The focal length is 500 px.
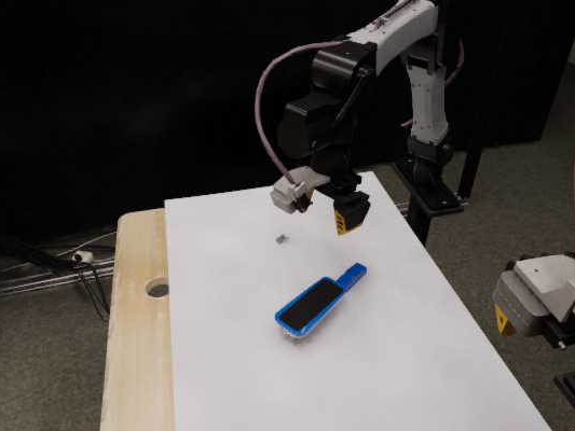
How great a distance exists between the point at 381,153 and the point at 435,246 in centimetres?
60.4

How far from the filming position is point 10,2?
58.32 inches

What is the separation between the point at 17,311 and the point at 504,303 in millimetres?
1748

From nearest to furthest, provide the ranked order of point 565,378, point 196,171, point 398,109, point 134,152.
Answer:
point 565,378 < point 134,152 < point 196,171 < point 398,109

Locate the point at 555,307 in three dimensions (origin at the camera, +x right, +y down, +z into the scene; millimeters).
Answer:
(169, 58, 313)

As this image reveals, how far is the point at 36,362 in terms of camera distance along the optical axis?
153.7cm

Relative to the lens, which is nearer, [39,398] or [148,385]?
[148,385]

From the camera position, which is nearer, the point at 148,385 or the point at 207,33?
the point at 148,385

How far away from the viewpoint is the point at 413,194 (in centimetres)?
112.5

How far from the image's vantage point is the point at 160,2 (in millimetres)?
1645

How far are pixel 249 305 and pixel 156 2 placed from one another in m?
1.22

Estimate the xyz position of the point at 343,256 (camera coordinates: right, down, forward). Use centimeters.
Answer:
(10.8, 8.0, 95.3)

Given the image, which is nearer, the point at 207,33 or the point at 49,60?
the point at 49,60

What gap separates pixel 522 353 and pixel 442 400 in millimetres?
993

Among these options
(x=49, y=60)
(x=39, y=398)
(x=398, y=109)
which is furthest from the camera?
(x=398, y=109)

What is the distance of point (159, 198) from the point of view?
6.750 feet

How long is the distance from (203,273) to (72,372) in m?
0.85

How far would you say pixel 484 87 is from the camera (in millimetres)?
1850

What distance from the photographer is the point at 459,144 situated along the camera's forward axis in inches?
97.24

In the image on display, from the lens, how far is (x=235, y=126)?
2021 mm

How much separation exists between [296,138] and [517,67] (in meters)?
2.01

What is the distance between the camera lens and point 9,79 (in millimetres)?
1581

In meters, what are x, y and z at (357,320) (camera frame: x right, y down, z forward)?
(0.117, 0.176, 0.829)
